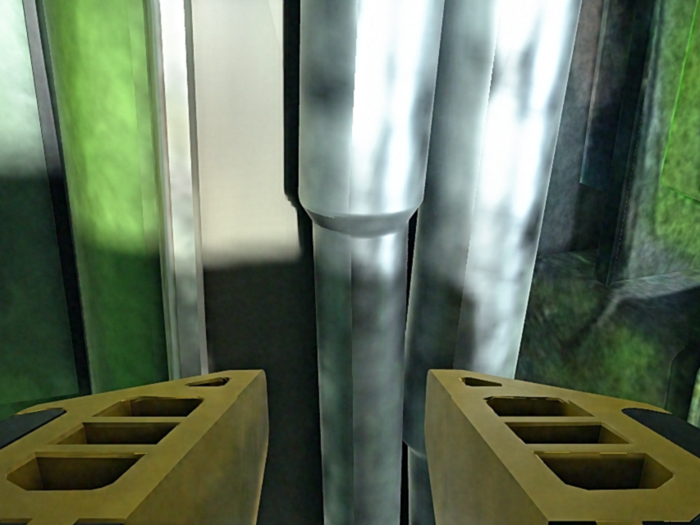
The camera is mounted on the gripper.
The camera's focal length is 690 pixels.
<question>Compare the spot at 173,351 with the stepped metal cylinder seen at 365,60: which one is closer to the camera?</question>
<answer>stepped metal cylinder seen at 365,60</answer>
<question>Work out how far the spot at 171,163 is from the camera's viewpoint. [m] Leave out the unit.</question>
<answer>0.120</answer>
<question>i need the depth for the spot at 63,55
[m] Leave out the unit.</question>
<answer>0.145</answer>
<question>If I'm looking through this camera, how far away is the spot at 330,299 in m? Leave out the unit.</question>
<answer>0.129</answer>
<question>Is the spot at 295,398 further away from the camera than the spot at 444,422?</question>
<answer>yes</answer>
